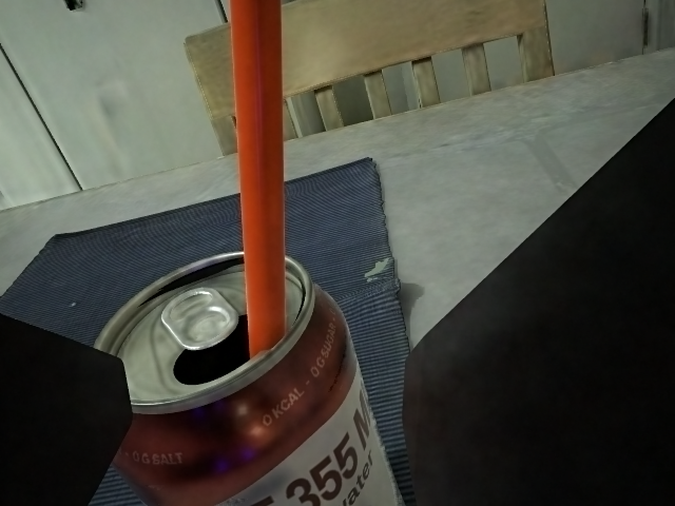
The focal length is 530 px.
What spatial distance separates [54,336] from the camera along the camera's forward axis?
6.1 centimetres

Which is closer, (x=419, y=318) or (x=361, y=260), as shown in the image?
(x=419, y=318)

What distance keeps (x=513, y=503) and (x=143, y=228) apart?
1.646 feet

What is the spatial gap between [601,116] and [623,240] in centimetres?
49.0

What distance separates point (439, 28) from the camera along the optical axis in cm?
62.9

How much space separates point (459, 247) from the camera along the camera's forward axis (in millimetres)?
345

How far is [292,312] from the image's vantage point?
12.6cm

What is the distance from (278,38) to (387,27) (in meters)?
0.594

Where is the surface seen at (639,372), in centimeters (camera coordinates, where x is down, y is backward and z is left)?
(0.5, -2.2, -1.2)

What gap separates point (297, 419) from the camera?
0.112 metres

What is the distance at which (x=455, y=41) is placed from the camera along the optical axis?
631 millimetres

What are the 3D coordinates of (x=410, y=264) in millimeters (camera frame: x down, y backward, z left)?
(7, -343, -47)

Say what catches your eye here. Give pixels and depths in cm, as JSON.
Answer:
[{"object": "orange straw", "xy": [248, 38], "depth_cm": 8.7}]

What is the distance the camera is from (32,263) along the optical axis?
49.7cm

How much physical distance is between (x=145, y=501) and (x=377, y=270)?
23.7cm

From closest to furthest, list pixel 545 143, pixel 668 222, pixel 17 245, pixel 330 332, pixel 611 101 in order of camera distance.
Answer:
pixel 668 222 → pixel 330 332 → pixel 545 143 → pixel 611 101 → pixel 17 245

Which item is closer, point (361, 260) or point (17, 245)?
point (361, 260)

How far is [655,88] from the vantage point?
470 millimetres
